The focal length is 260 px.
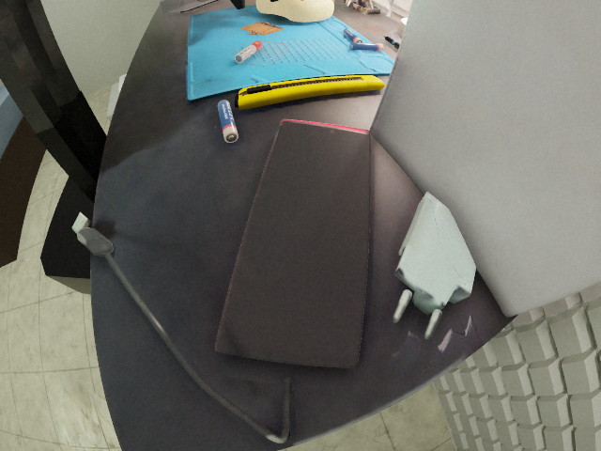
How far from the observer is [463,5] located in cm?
6.7

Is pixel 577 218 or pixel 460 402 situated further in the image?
pixel 460 402

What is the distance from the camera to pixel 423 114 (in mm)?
124

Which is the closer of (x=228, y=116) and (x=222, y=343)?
(x=222, y=343)

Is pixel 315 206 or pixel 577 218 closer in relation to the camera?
pixel 577 218

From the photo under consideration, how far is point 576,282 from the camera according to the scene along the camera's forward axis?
67 millimetres

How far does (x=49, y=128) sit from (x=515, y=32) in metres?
0.739

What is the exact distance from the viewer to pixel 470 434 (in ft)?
1.500

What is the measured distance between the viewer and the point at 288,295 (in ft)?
0.373

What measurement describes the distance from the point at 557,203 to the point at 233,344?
15.3 centimetres

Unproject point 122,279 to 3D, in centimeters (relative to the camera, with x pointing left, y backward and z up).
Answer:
(9.5, -11.4, -2.9)

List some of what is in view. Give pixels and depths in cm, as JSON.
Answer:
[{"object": "brown battery cover", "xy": [264, 28], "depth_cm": 27.7}, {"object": "black phone", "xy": [308, 273], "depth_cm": 11.9}, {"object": "yellow utility knife", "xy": [342, 84], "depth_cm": 19.6}, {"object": "white charger plug", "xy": [443, 266], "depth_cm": 11.3}]

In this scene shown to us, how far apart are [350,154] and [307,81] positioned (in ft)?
0.291

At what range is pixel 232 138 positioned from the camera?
0.165 meters

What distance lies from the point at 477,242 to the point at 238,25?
38.9 cm

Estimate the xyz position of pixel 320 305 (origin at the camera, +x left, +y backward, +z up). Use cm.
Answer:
(-0.9, -11.2, -3.6)

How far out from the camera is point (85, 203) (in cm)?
67.3

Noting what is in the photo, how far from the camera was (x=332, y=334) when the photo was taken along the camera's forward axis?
0.348ft
